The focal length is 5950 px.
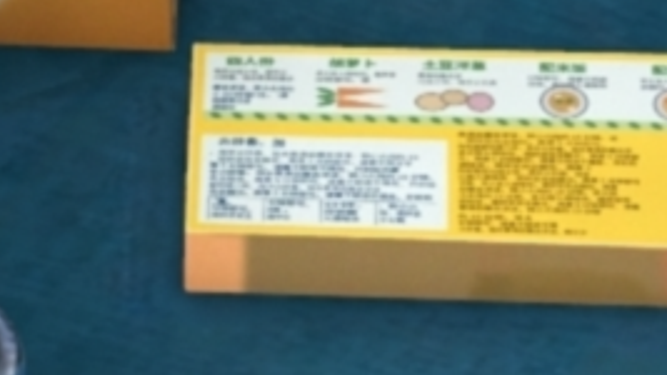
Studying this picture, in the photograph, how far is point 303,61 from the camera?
1.54 metres

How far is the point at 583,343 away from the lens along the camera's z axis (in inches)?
58.75

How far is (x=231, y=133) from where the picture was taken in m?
1.52

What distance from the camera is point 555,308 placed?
1.50 meters

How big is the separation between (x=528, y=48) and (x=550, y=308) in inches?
4.09

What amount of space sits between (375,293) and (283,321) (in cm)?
2.5

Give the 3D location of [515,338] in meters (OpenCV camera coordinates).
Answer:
(0.046, 0.038, 1.493)

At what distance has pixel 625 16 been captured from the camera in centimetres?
159.2

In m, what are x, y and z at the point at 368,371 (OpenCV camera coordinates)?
(0.009, 0.046, 1.483)

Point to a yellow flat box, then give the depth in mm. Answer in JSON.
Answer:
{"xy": [623, 141], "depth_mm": 1519}

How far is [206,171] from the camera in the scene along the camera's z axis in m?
1.51

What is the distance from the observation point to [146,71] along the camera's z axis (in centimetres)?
157.1

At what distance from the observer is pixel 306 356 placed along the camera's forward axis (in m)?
1.49

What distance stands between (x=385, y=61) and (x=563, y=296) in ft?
0.28
